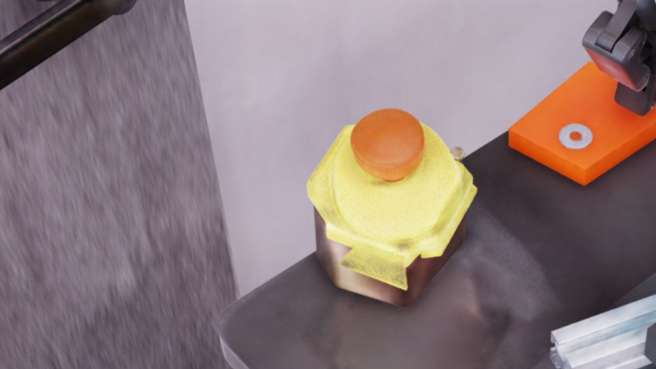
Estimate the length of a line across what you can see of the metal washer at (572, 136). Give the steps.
Actual size ≈ 1.9 cm
Endpoints: (558, 136), (592, 136)
Size in pixels = 592 − 558 = 34 px
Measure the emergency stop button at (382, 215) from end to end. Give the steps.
Actual size ≈ 10.4 cm
Endpoints: (335, 285), (437, 135)
Size in pixels = √((437 − 335)² + (285 − 135)²) = 181 px
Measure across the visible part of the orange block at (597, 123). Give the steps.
Actual size ≈ 6.1 cm
Endpoints: (563, 83), (626, 157)
Size in pixels = √((626 − 563)² + (157 − 83)²) = 97 px
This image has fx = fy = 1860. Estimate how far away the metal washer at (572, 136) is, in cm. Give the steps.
Distance from the camera = focal length × actual size ÷ size in pixels = 1860 × 1.9 ÷ 34 = 103.9 cm
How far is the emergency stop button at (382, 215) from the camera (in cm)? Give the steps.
Distance from the camera = focal length × actual size ÷ size in pixels = 1860 × 10.4 ÷ 181 = 106.9 cm
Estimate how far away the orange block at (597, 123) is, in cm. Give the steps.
Distance from the camera = focal length × actual size ÷ size in pixels = 1860 × 6.1 ÷ 97 = 117.0 cm
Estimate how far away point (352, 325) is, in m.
1.041
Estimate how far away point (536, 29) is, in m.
1.978
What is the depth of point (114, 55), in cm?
116.2
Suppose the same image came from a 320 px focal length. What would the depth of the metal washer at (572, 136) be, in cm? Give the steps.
Distance from the camera = focal length × actual size ÷ size in pixels = 320 × 1.9 ÷ 34 = 17.9 cm
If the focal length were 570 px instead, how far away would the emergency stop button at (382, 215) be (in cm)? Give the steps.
Distance from the camera = focal length × actual size ÷ size in pixels = 570 × 10.4 ÷ 181 = 32.8 cm
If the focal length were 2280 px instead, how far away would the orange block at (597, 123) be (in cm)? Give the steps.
Distance from the camera = focal length × actual size ÷ size in pixels = 2280 × 6.1 ÷ 97 = 143.4 cm
